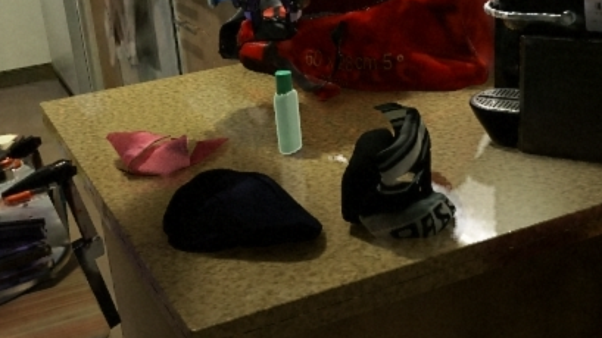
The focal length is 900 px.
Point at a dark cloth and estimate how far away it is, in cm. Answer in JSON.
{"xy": [221, 221], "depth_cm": 99.3}
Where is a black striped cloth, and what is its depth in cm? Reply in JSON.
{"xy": [383, 200], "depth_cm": 98.9}
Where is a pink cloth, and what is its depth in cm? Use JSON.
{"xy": [131, 149], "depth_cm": 123.9}
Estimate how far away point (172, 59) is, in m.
3.026
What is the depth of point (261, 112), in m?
1.443
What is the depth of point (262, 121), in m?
1.403
